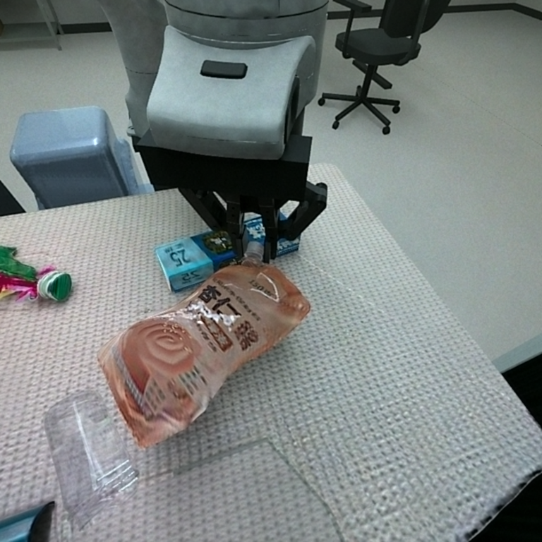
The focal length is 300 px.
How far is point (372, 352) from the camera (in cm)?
41.6
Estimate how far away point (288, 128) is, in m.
0.152
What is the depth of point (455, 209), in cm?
170.9
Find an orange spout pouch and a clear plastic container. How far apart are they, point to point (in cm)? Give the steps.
Orange spout pouch: pixel (241, 303), depth ≈ 28.4 cm
Clear plastic container: pixel (103, 458), depth ≈ 28.6 cm
Offset across the image ≈ 19.8 cm
Depth offset = 28.6 - 28.4 = 0.2 cm
Distance = √(offset across the image² + depth offset²) = √(19.8² + 0.2²) = 19.8 cm
